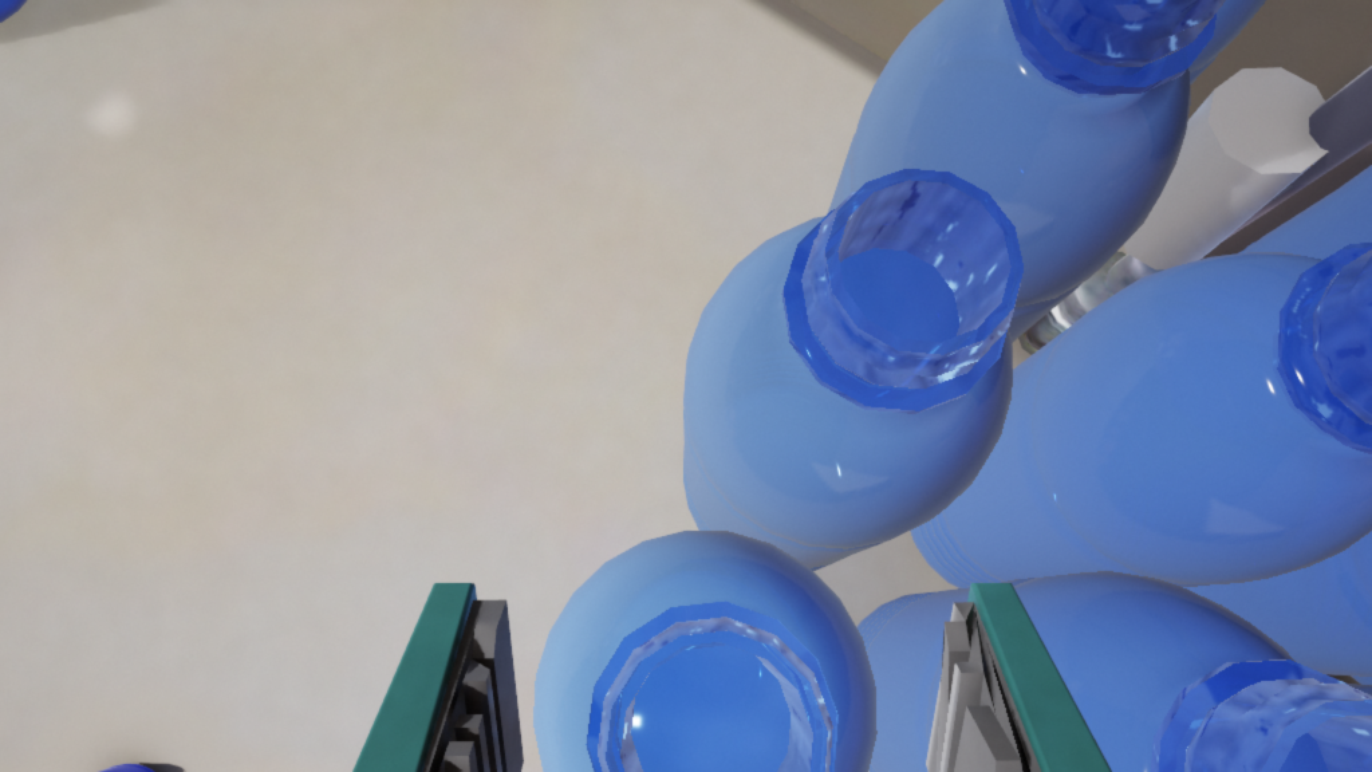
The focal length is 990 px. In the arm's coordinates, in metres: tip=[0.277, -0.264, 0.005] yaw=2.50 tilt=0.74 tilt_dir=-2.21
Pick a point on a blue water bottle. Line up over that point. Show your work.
Blue water bottle: pixel (834, 425)
Where the gripper would land: (712, 667)
Gap right in the image ≈ 0.018 m
Gap up in the image ≈ 0.035 m
Image right, in the arm's axes = (cos(yaw), sin(yaw)) = (cos(2.50), sin(2.50)) = (-0.801, 0.598)
Image up, in the arm's axes = (-sin(yaw), cos(yaw)) = (-0.598, -0.801)
Move = gap right · image right + gap up · image up = 0.018 · (-0.801, 0.598) + 0.035 · (-0.598, -0.801) = (-0.035, -0.017) m
Target = tip + move = (0.277, -0.264) + (-0.035, -0.017) = (0.242, -0.281) m
Length of the move = √((-0.035)² + (-0.017)²) = 0.039 m
Lined up before moving (within 0.02 m)? 0.039 ≥ 0.02, so no
